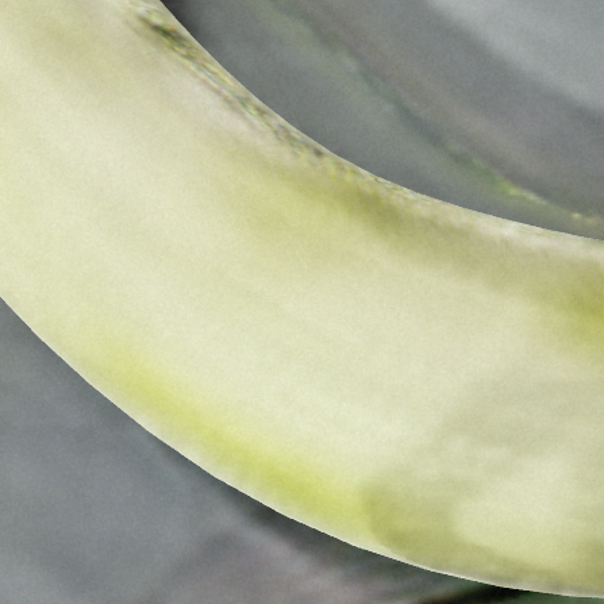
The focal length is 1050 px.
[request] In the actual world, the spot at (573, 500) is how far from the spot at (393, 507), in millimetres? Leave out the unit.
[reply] 23
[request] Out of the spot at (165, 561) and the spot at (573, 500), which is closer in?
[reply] spot at (573, 500)
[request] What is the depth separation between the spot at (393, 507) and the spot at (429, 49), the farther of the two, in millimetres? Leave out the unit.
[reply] 56
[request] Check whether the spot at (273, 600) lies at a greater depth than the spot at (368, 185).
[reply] yes
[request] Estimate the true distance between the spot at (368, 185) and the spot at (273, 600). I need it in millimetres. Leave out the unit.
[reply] 76
